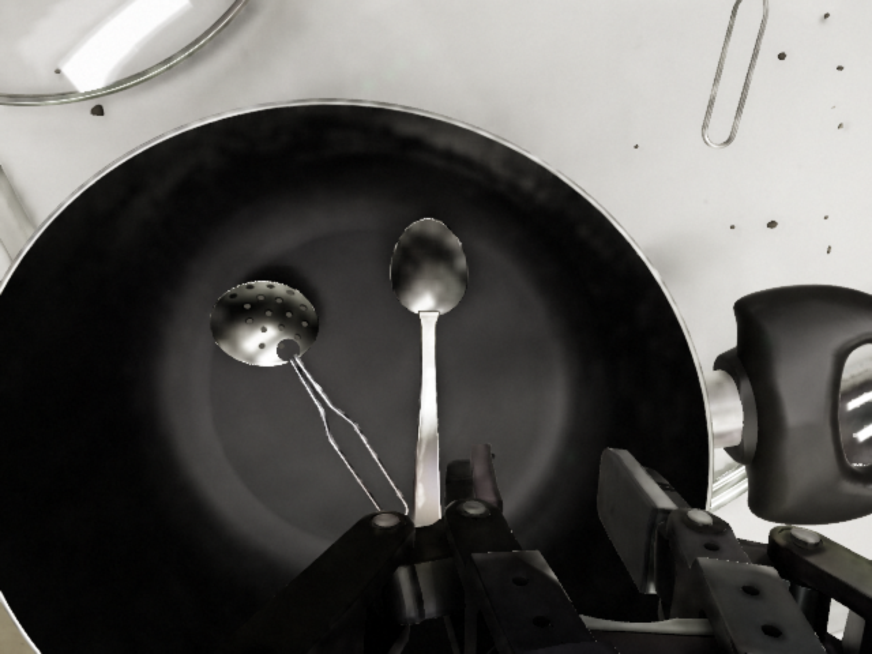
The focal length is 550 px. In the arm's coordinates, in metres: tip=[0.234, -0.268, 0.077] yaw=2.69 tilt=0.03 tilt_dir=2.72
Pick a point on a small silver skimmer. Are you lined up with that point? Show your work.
Small silver skimmer: pixel (271, 304)
Going straight down, the gripper lands at: (496, 373)
Offset right in the image ~ -0.110 m
Offset up in the image ~ 0.034 m
Image right, in the arm's axes = (cos(yaw), sin(yaw)) = (cos(2.69), sin(2.69)) = (-0.900, 0.436)
Image up, in the arm's axes = (-sin(yaw), cos(yaw)) = (-0.436, -0.900)
Move = offset right * image right + offset up * image up = -0.110 * (-0.900, 0.436) + 0.034 * (-0.436, -0.900) = (0.084, -0.079) m
Goal = tip + move = (0.234, -0.268) + (0.084, -0.079) = (0.318, -0.347) m
Distance to move = sqrt(0.084**2 + (-0.079)**2) = 0.115 m
Lined up (within 0.02 m)? 0.115 >= 0.02, so no
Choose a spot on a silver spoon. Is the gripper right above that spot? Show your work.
Silver spoon: pixel (432, 245)
Going straight down, the gripper lands at: (496, 373)
Offset right in the image ~ -0.034 m
Offset up in the image ~ 0.063 m
Image right, in the arm's axes = (cos(yaw), sin(yaw)) = (cos(2.69), sin(2.69)) = (-0.900, 0.436)
Image up, in the arm's axes = (-sin(yaw), cos(yaw)) = (-0.436, -0.900)
Move = offset right * image right + offset up * image up = -0.034 * (-0.900, 0.436) + 0.063 * (-0.436, -0.900) = (0.003, -0.072) m
Goal = tip + move = (0.234, -0.268) + (0.003, -0.072) = (0.237, -0.340) m
Distance to move = sqrt(0.003**2 + (-0.072)**2) = 0.072 m
Lined up (within 0.02 m)? 0.072 >= 0.02, so no
